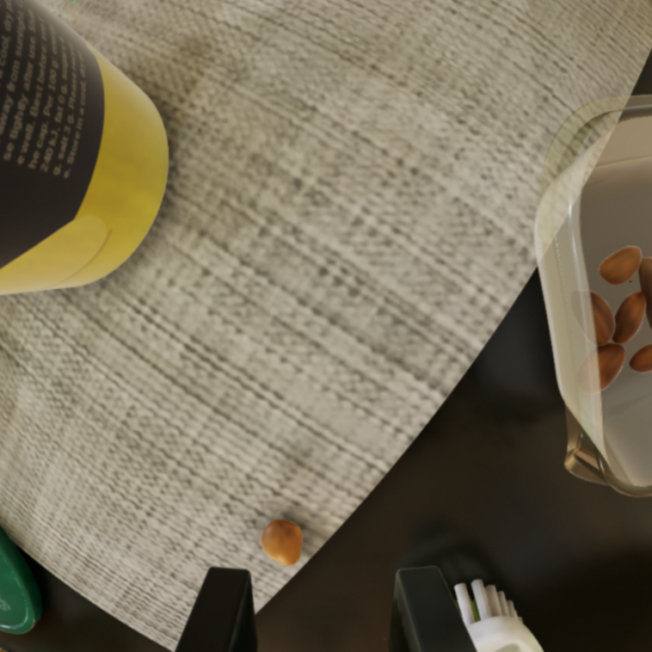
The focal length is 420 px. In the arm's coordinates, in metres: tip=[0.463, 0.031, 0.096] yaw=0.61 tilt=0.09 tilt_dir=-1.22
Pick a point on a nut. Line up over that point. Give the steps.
Nut: pixel (286, 536)
Going straight down, the gripper lands at: (328, 495)
Gap right in the image ≈ -0.011 m
Gap up in the image ≈ -0.008 m
Image right, in the arm's axes = (cos(yaw), sin(yaw)) = (cos(0.61), sin(0.61)) = (0.820, 0.573)
Image up, in the arm's axes = (-sin(yaw), cos(yaw)) = (-0.573, 0.820)
Move = gap right × image right + gap up × image up = -0.011 × (0.820, 0.573) + (-0.008) × (-0.573, 0.820) = (-0.004, -0.013) m
Target = tip + move = (0.463, 0.031) + (-0.004, -0.013) = (0.459, 0.018) m
Length of the move = √((-0.004)² + (-0.013)²) = 0.014 m
Lined up already (within 0.02 m)? 0.014 < 0.02, so yes
